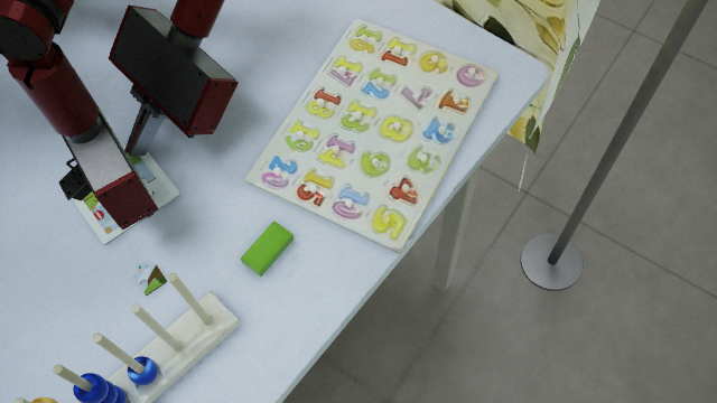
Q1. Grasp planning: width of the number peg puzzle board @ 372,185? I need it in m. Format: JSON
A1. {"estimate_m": 0.215}

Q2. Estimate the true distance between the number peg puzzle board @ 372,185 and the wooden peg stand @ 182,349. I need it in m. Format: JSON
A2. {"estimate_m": 0.288}

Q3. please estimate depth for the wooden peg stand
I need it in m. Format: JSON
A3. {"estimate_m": 0.737}

